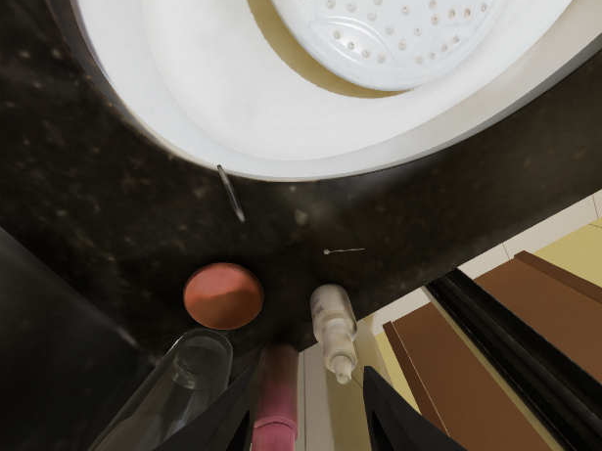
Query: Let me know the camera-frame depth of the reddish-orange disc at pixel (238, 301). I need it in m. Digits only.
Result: 0.177
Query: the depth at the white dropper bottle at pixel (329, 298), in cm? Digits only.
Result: 16.9
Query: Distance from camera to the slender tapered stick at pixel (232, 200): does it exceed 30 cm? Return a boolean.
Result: false
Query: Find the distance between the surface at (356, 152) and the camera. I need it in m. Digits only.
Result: 0.211
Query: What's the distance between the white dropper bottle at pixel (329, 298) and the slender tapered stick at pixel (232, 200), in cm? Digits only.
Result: 9.5
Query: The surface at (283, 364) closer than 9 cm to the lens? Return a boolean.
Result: false
